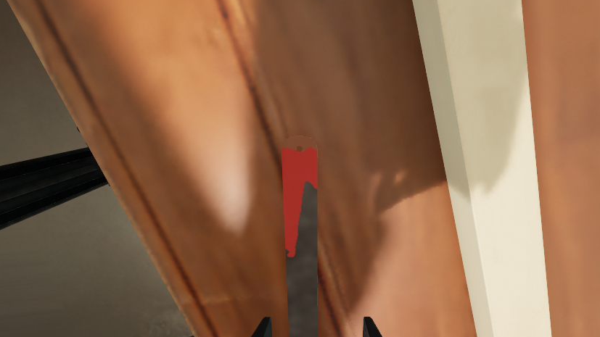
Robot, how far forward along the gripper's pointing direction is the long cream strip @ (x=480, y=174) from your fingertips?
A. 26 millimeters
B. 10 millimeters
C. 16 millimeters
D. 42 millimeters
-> A.
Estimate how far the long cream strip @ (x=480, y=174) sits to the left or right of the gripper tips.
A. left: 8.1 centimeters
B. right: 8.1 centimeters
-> B.
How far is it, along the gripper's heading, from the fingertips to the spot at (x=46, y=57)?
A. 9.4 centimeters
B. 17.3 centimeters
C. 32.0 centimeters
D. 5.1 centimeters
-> D.
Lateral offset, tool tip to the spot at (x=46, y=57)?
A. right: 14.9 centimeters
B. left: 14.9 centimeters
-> B.
